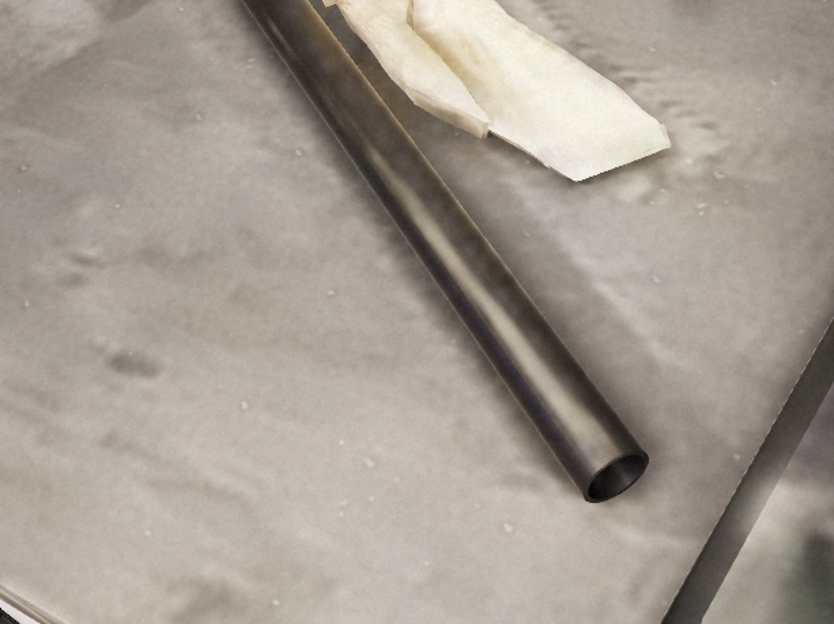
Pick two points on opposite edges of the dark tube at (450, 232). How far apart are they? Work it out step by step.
Physical size ≈ 2.1 cm
Edges: (417, 256), (471, 219)
Apparent size = √((471 − 417)² + (256 − 219)²) = 65 px
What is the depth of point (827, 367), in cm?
31.2
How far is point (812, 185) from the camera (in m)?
0.39
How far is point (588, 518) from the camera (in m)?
0.33
